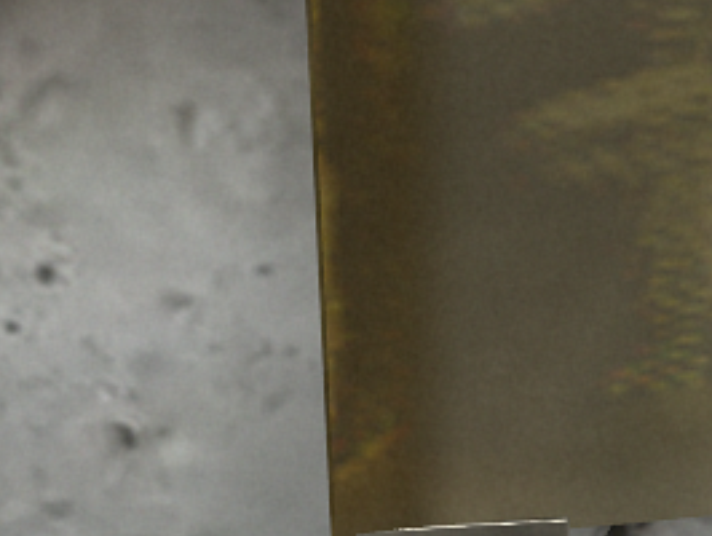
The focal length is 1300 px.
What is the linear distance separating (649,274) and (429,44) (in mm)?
17

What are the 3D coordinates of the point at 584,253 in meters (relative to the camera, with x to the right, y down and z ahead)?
(0.011, -0.001, 0.064)

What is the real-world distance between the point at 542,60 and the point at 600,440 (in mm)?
23

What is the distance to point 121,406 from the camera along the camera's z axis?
5.61 inches

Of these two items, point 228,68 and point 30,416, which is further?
point 30,416

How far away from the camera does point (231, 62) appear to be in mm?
118

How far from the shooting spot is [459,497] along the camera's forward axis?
0.073 metres

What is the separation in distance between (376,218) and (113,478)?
0.307 feet

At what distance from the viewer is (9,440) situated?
5.77 inches

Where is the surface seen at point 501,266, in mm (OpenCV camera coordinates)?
(7, 0, 65)

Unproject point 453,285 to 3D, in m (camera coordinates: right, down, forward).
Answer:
(0.005, 0.001, 0.065)

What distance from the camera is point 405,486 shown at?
72 mm

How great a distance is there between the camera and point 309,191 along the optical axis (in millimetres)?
126

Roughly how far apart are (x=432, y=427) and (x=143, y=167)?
63 millimetres

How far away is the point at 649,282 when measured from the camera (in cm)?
6.6

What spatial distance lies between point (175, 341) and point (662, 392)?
7.6 cm

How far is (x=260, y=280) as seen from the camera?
132 millimetres

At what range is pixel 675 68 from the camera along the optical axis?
0.059 metres
